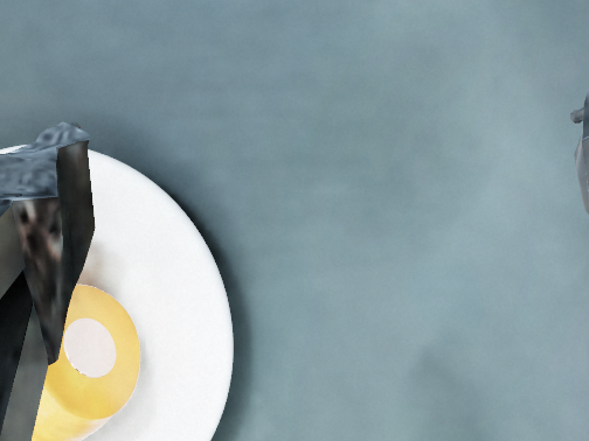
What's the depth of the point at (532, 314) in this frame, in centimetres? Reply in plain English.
It's 28 centimetres away.

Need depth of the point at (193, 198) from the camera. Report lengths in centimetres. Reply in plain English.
Looks like 29 centimetres.

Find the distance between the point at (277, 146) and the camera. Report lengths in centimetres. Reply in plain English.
I'd estimate 28 centimetres.

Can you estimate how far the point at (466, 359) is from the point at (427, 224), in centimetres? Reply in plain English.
The distance is about 3 centimetres.

